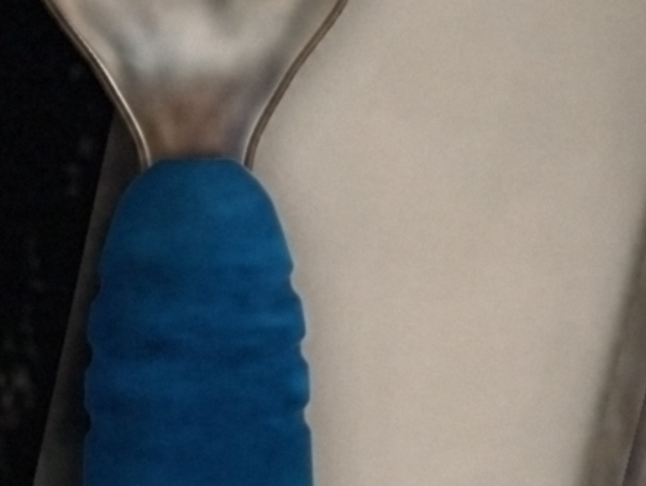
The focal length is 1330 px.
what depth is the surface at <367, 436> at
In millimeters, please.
~133 mm
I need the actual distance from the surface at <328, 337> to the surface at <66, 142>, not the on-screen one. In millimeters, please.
~32 mm
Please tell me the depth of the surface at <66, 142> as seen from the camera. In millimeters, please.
~115 mm
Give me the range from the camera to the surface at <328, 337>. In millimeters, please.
~130 mm
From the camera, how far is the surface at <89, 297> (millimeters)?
~118 mm
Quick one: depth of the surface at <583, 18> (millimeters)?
~131 mm
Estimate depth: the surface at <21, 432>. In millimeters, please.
~119 mm
